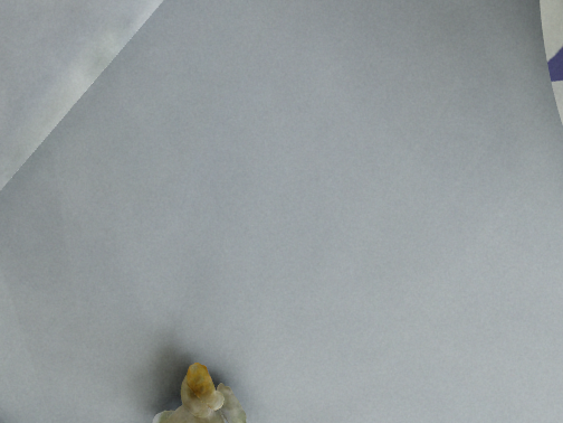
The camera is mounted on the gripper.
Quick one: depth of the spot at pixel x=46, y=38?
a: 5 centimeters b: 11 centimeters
b: 11 centimeters
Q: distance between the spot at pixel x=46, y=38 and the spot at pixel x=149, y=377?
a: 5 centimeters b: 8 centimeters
b: 8 centimeters
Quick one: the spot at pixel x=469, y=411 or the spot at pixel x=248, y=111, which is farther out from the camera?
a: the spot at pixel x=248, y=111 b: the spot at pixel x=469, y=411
b: the spot at pixel x=469, y=411
